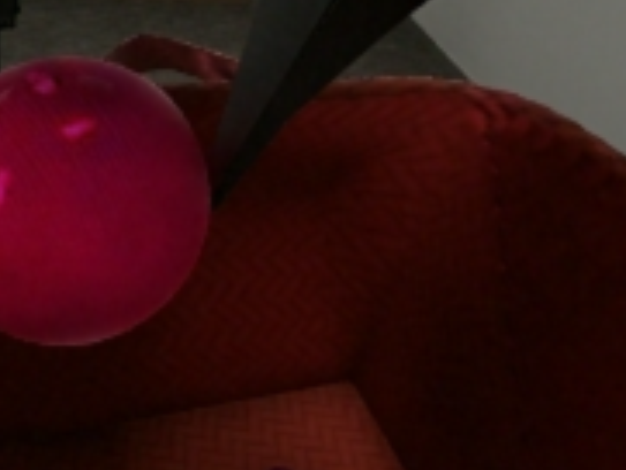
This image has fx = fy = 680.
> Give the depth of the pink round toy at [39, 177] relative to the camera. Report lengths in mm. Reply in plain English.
The distance from the camera to the pink round toy at [39, 177] is 134 millimeters.
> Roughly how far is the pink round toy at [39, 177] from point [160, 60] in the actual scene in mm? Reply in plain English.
In the real scene, the pink round toy at [39, 177] and point [160, 60] are separated by 206 millimeters, point to point.
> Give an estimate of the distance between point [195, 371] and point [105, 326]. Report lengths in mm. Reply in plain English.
distance from point [195, 371] to point [105, 326] is roughly 170 millimeters
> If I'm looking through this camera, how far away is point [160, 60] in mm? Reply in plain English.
Point [160, 60] has a depth from the camera of 325 millimeters.
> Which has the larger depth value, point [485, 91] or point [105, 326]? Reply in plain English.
Of point [485, 91] and point [105, 326], the camera is farther from point [485, 91].
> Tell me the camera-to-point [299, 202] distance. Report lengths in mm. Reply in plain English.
Relative to the camera, point [299, 202] sits at a depth of 297 millimeters.
